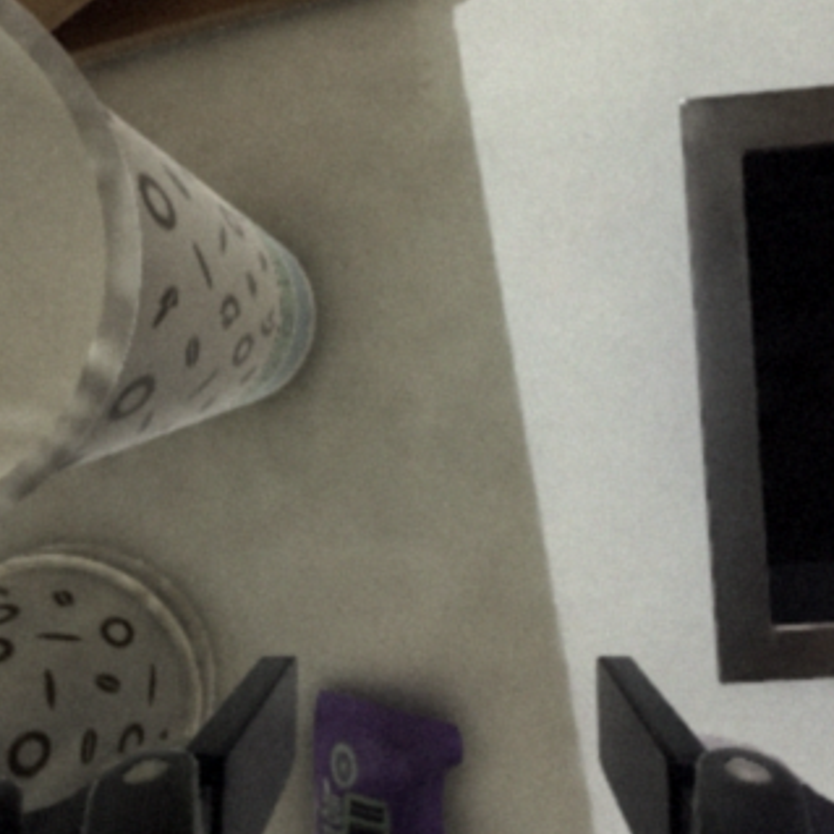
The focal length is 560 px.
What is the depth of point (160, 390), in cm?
8.8
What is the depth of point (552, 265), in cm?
17.8
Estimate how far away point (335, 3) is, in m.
0.174
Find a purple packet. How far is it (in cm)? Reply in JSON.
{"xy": [383, 803], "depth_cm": 16.7}
